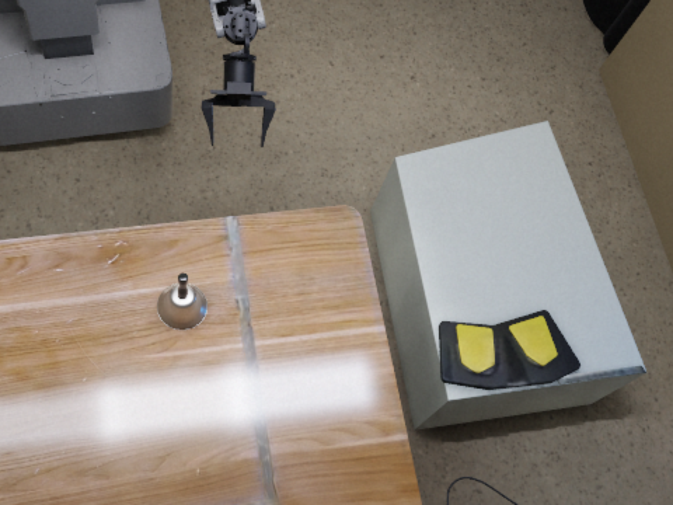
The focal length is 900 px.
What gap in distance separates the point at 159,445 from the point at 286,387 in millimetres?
207

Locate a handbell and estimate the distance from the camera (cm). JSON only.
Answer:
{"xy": [175, 305], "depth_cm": 133.0}

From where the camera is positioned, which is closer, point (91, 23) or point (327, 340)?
point (327, 340)

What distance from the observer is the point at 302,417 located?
1345 millimetres

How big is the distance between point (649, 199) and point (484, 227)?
2.404ft

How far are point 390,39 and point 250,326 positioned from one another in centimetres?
157.4

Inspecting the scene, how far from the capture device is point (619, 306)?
2.15m

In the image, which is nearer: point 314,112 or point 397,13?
point 314,112

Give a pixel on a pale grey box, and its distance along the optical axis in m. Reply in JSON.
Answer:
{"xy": [467, 227], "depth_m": 2.161}

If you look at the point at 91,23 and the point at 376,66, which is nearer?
the point at 91,23

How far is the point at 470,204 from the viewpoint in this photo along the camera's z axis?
2188 millimetres

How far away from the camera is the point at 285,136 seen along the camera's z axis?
99.95 inches

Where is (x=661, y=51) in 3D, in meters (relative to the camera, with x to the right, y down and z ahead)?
(0.894, -0.555, 2.497)

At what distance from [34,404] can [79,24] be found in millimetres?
1143

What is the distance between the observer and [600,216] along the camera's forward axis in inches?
102.65

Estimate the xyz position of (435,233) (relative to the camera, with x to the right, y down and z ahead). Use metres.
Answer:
(0.235, -0.045, 2.141)

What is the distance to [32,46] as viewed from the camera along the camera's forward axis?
2.24 metres

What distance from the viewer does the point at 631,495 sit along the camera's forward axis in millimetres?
2294

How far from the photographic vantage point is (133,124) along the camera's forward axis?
2375 mm
